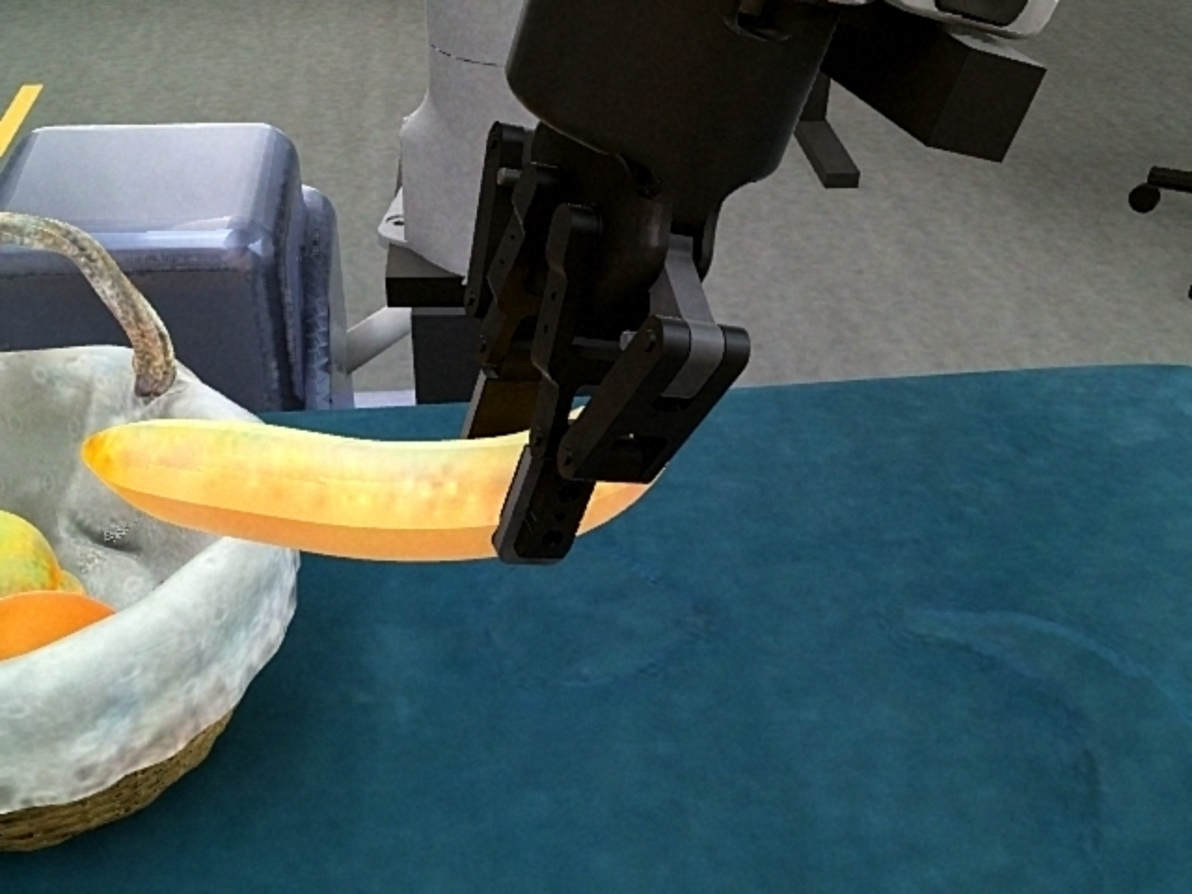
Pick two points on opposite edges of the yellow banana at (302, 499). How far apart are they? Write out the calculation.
Physical size ~ 3.6 cm
Endpoints: (301, 551), (305, 430)
Apparent size = sqrt((305 - 301)**2 + (551 - 430)**2) = 121 px
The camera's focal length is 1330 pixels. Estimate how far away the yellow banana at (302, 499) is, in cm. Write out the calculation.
Distance = focal length * physical size / apparent size = 1330 * 3.6 / 121 = 39.6 cm
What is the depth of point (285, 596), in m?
0.515
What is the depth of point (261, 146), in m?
0.968
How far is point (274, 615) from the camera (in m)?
0.504
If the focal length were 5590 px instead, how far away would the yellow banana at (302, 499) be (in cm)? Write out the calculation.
Distance = focal length * physical size / apparent size = 5590 * 3.6 / 121 = 166.3 cm
